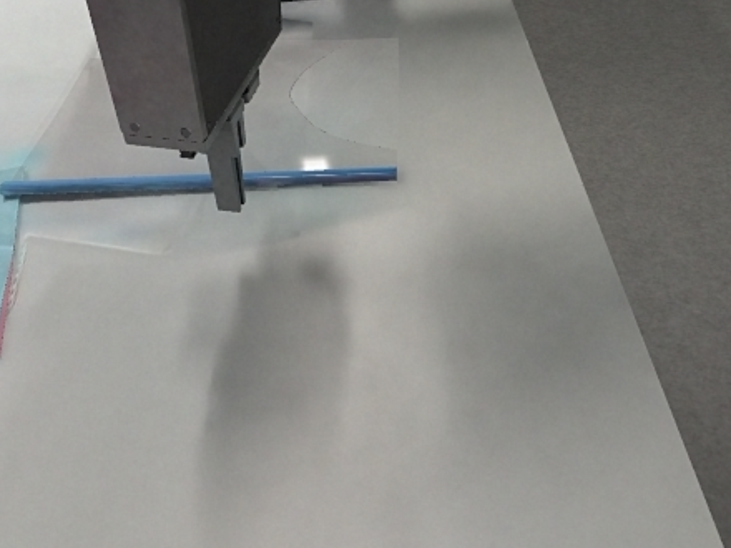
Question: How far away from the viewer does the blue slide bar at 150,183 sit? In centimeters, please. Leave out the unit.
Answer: 56

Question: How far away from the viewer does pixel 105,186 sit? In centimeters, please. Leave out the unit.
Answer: 56

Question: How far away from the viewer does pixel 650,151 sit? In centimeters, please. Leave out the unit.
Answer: 180

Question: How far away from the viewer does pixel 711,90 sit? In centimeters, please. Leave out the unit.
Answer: 197

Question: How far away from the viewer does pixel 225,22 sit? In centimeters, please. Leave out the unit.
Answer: 37

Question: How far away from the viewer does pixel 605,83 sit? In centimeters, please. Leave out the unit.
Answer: 204

